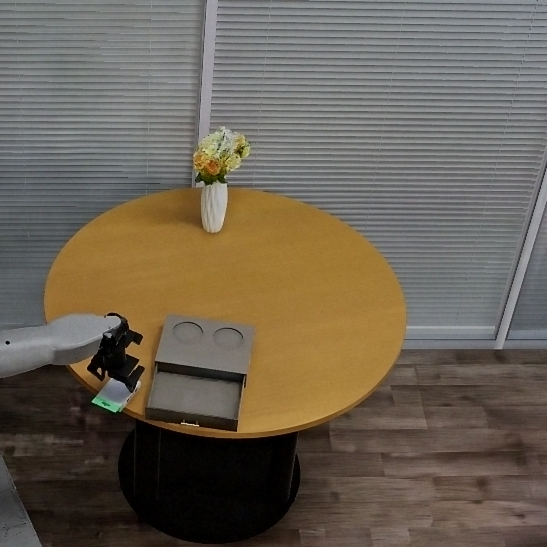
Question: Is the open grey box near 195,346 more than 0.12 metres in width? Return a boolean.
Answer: True

